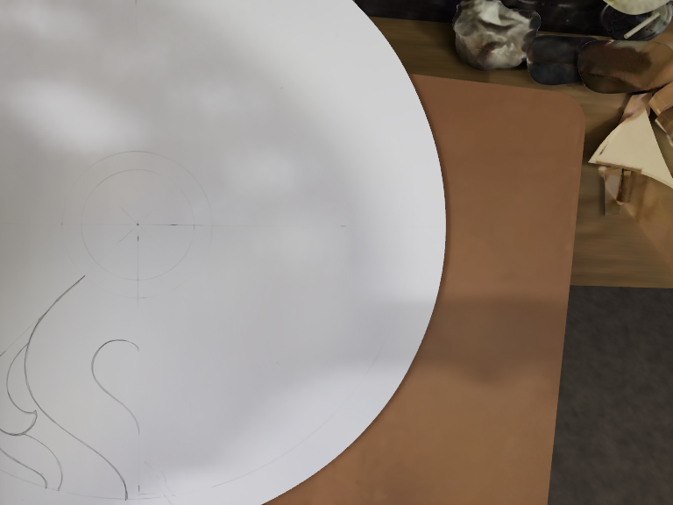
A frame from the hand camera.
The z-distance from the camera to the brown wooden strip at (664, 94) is 31.4 in.
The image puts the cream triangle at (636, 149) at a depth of 29.7 in.
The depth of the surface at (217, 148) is 26.1 in.
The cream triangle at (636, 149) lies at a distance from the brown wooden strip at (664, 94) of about 4.1 in.
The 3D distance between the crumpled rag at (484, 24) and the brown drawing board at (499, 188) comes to 8.9 in.
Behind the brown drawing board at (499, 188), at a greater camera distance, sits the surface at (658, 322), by 20.8 in.
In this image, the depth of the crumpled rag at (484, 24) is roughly 31.2 in.
